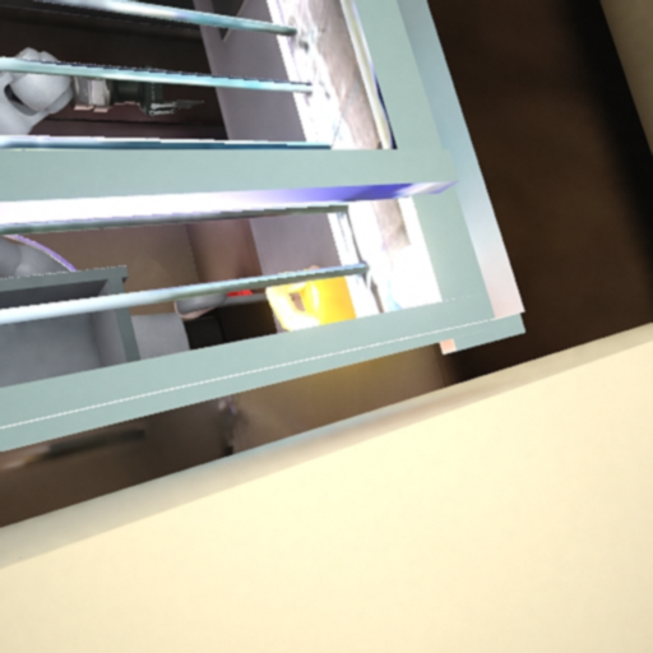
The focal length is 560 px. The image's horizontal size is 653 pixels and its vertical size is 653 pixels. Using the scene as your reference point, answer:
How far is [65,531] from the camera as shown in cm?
39.2

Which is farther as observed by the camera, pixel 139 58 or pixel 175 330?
pixel 139 58

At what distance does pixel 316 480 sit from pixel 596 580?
33.2cm

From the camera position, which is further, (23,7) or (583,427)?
(23,7)

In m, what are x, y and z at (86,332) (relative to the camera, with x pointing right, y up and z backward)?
(-0.326, -0.008, -0.764)

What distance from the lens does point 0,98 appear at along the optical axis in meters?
0.96

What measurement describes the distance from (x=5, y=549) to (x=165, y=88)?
7.641ft

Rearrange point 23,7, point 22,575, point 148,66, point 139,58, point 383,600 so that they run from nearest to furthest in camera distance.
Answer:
point 22,575, point 383,600, point 148,66, point 23,7, point 139,58

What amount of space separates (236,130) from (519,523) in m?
1.19

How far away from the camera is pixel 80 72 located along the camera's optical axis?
0.63 meters

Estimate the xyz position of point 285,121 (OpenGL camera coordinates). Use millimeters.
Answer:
(-90, 443, -1220)

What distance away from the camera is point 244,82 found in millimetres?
734

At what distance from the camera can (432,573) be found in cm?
46.1

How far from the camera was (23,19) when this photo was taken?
1.83 meters

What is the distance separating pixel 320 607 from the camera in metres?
0.41

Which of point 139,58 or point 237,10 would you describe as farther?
point 139,58

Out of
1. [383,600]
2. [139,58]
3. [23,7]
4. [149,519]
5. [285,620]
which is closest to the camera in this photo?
[149,519]

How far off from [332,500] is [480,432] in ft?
0.56

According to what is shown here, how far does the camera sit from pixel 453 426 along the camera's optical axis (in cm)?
50.6

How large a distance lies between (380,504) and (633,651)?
338 mm

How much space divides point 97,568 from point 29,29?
2.07 meters

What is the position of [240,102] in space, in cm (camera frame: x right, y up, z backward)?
(-20.9, 54.4, -137.1)

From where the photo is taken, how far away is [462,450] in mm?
506
